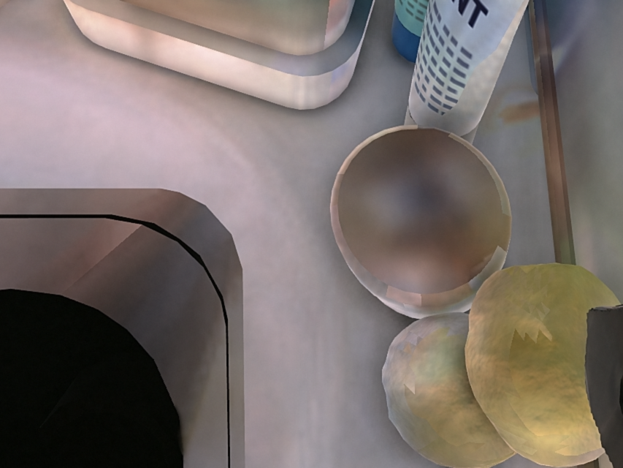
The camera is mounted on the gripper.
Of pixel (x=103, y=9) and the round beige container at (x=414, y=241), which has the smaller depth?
round beige container at (x=414, y=241)
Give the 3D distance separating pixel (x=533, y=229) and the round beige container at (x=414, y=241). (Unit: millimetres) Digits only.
60
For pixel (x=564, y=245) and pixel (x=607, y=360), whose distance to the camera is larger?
pixel (x=564, y=245)
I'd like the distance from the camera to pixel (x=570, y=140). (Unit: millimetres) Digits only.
280
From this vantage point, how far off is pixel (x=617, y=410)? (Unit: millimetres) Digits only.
102
